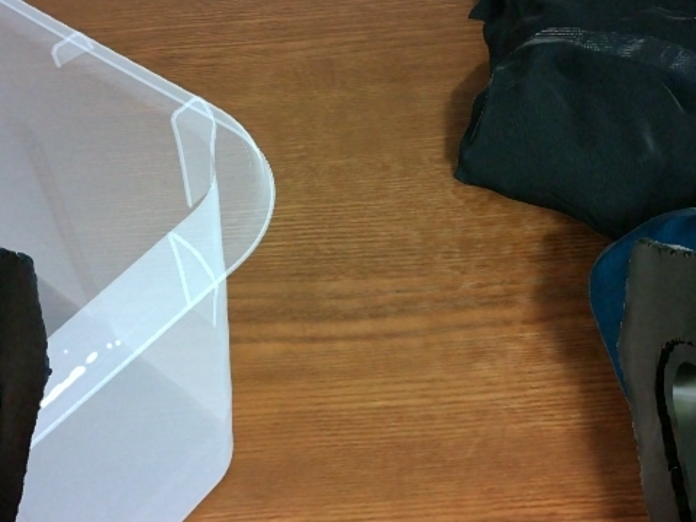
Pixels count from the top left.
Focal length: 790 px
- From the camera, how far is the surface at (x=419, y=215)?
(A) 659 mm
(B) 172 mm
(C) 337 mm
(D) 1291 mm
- C
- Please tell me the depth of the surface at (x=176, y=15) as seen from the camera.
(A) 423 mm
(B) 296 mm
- A
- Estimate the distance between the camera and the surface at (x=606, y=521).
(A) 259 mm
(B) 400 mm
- A
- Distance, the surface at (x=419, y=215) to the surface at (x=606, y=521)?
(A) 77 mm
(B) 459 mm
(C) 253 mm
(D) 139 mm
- D
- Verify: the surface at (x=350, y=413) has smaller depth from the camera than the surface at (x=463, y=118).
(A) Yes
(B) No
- A
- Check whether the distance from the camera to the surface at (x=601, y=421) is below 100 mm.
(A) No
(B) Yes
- A
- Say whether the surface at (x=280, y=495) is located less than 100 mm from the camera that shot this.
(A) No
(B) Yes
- A
